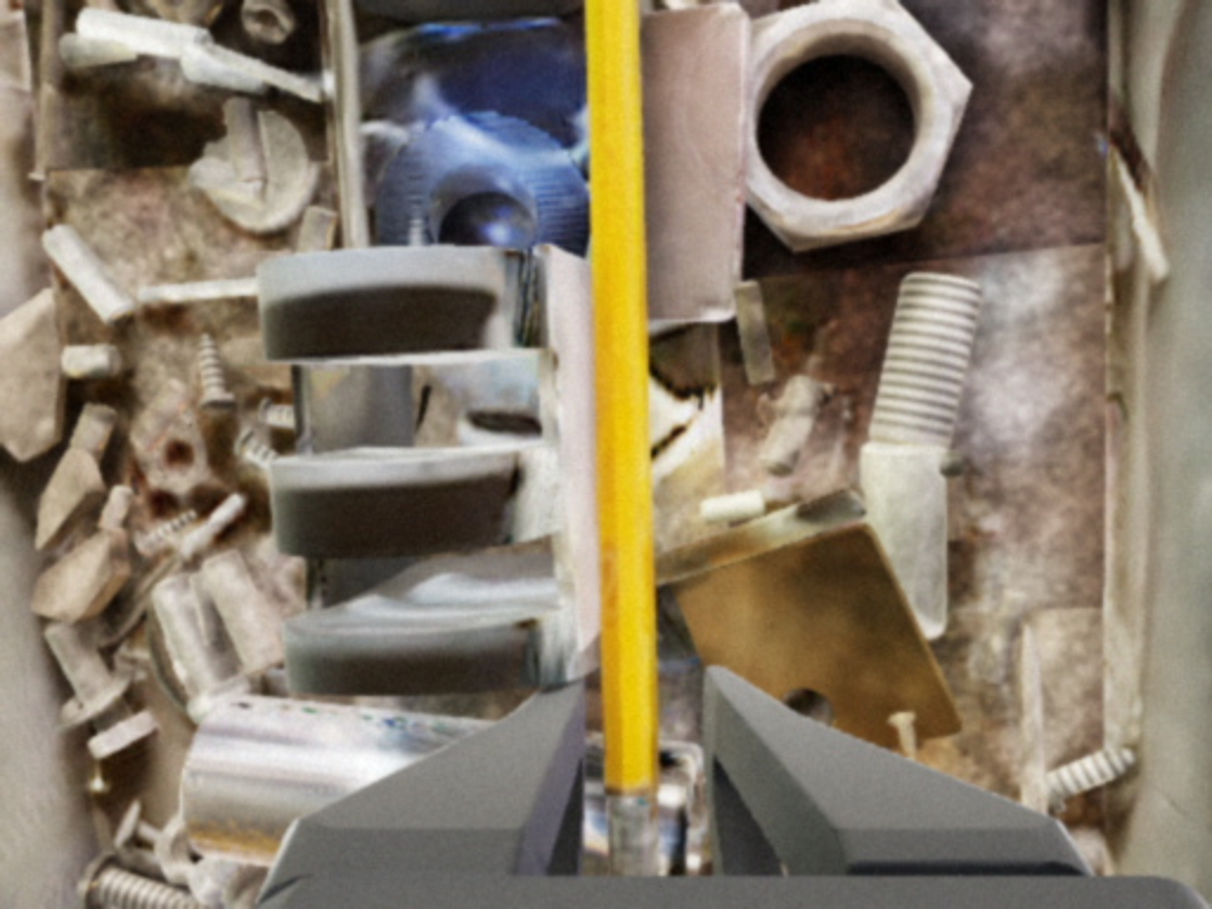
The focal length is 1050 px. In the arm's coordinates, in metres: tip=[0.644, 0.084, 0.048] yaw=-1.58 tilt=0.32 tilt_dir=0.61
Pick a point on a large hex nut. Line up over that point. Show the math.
Large hex nut: at (829, 27)
Spot straight below the gripper: (659, 672)
Offset right in the image: about 0.026 m
Offset up in the image: about 0.103 m
Image right, in the arm's axes = (cos(yaw), sin(yaw)) = (cos(-1.58), sin(-1.58)) = (-0.009, -1.000)
Image up, in the arm's axes = (-sin(yaw), cos(yaw)) = (1.000, -0.009)
Move = offset right * image right + offset up * image up = 0.026 * (-0.009, -1.000) + 0.103 * (1.000, -0.009) = (0.103, -0.027) m
Target = tip + move = (0.644, 0.084) + (0.103, -0.027) = (0.747, 0.057) m
Length of the move = sqrt(0.103^2 + (-0.027)^2) = 0.106 m
Lined up to begin with (within 0.02 m)? 0.106 >= 0.02, so no
